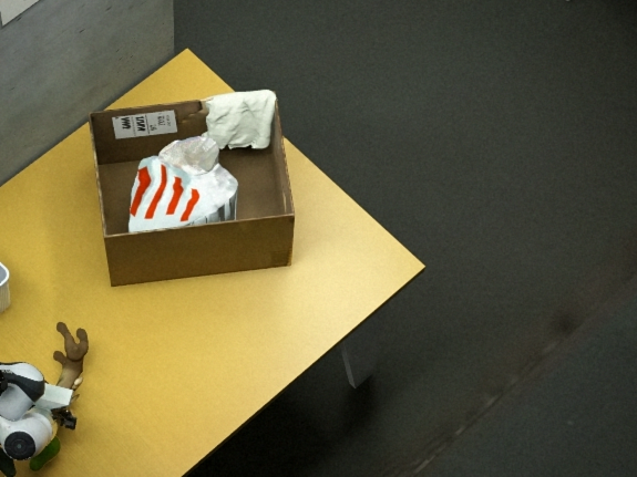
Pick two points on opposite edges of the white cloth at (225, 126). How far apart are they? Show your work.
True size: about 32.1 cm
Edges: (158, 157), (274, 105)
Size in the image = sqrt((274 - 158)^2 + (157 - 105)^2) = 127 px
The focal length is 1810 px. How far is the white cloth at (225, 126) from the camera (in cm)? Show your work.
Distance from the camera = focal length * true size / size in the image = 1810 * 32.1 / 127 = 457.5 cm
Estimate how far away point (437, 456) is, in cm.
522.3
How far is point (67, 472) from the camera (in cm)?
432.3
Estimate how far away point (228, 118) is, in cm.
457.4
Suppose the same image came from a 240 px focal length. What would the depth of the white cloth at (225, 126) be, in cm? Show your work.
Distance from the camera = focal length * true size / size in the image = 240 * 32.1 / 127 = 60.7 cm
